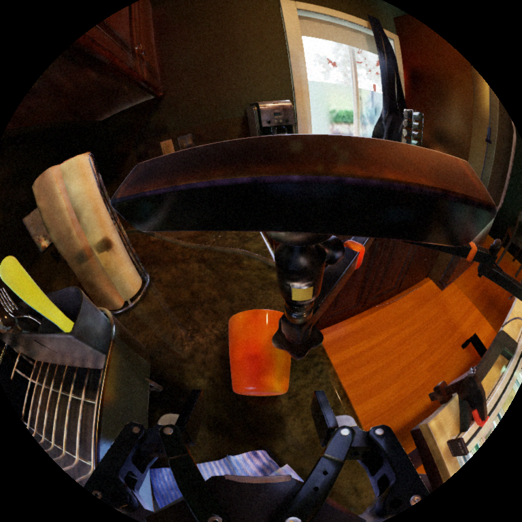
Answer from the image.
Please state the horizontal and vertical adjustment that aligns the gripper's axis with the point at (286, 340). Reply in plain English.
The gripper should go 2.3cm to the right and 3.2cm up.

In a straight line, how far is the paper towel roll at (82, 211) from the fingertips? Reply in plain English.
I estimate 34.1cm.

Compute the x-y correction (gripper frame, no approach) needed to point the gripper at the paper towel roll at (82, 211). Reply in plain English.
It's 27.7cm to the left and 17.0cm up.

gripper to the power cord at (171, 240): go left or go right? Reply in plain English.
Should be left.

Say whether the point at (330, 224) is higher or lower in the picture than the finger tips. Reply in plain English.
The point at (330, 224) is higher in the picture.

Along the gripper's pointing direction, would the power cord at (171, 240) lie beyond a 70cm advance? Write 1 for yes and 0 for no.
0

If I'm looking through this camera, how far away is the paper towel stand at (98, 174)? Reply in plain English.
Its depth is about 23.3cm.

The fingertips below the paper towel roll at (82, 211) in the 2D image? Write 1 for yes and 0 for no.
1.

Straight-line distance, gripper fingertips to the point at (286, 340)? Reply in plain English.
I estimate 5.0cm.

